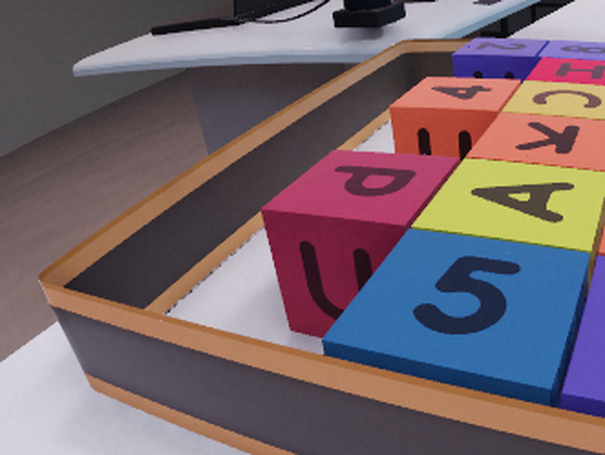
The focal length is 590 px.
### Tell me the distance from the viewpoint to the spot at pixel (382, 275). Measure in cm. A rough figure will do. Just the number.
14

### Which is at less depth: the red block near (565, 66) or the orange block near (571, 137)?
orange block

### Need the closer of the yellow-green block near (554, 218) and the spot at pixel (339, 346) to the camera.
spot at pixel (339, 346)

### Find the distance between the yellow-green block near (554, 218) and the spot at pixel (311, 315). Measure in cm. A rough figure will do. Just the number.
9

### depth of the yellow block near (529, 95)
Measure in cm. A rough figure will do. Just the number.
24

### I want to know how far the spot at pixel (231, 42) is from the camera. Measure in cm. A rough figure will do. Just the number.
87

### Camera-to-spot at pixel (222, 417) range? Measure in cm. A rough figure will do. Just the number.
16

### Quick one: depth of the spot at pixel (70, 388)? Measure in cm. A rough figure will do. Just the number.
21

